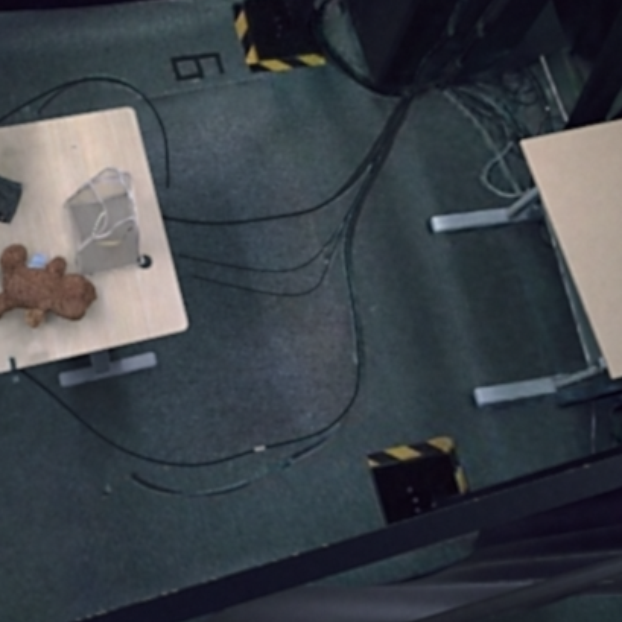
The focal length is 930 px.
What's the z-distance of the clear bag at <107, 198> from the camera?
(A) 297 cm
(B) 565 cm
A
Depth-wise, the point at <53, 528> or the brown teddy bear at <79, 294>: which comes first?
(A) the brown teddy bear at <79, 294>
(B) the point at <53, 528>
A
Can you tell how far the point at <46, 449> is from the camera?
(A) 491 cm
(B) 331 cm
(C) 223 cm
B
